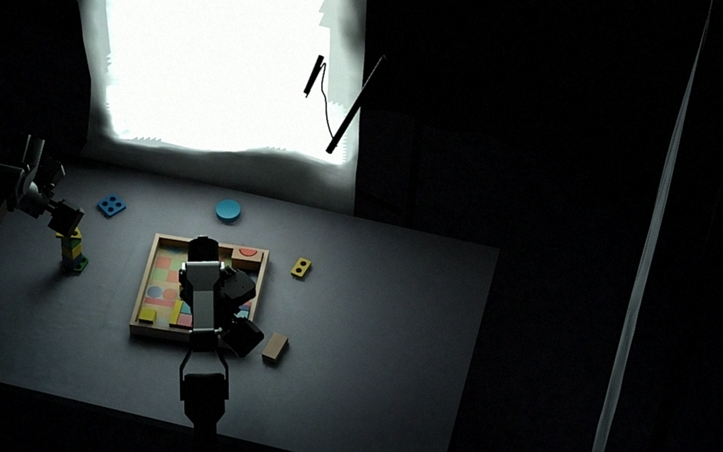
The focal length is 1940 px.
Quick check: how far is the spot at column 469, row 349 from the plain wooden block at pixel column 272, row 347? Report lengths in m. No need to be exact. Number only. 0.4
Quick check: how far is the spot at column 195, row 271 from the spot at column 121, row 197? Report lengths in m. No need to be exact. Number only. 0.6
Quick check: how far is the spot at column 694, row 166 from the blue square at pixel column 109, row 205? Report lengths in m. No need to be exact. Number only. 1.6
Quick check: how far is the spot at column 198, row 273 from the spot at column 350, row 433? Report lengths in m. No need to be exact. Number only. 0.5
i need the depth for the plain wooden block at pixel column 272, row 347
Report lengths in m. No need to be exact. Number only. 3.8
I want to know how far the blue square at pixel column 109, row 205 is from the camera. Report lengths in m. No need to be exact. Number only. 4.0
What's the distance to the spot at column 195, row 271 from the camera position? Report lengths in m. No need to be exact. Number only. 3.4
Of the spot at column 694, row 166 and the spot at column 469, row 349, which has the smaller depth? spot at column 694, row 166
